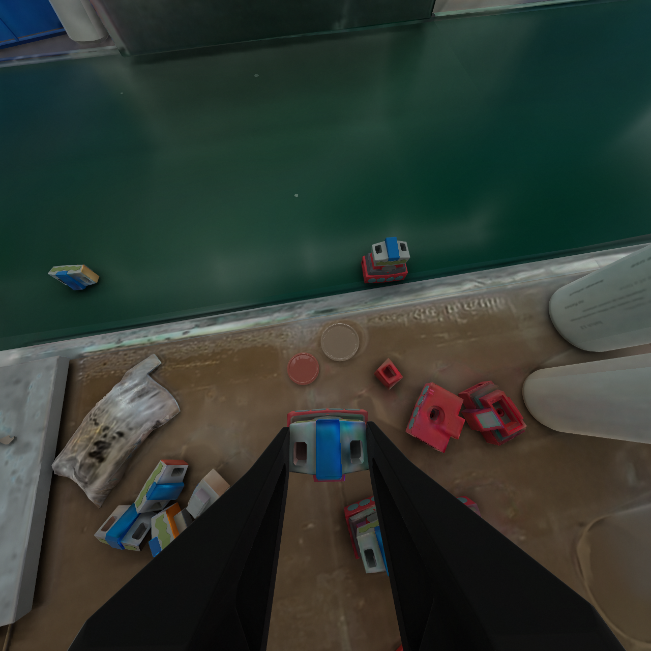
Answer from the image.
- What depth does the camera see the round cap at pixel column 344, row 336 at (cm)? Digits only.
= 24.2
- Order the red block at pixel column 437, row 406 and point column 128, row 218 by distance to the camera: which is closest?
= red block at pixel column 437, row 406
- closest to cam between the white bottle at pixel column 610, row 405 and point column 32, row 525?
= white bottle at pixel column 610, row 405
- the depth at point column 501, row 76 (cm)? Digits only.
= 40.1
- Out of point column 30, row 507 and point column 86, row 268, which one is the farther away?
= point column 86, row 268
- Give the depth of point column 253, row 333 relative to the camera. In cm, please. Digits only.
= 24.6
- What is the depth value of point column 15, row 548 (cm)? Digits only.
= 17.5
